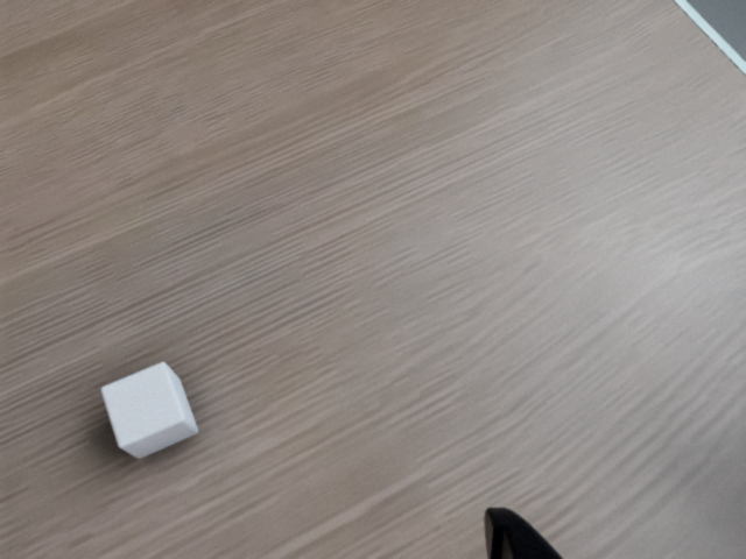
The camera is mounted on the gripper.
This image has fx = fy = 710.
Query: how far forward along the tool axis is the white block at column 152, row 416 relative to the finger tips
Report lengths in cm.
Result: 6.2cm
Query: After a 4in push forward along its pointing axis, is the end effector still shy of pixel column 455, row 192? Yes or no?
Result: Yes
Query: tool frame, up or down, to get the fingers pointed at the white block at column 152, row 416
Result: Down
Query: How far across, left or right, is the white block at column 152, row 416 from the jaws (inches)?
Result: 2.7in to the left
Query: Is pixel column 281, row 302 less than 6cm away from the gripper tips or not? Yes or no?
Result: No
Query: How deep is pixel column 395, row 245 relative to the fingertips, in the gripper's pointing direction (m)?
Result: 0.123m
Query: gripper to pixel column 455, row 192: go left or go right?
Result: Right
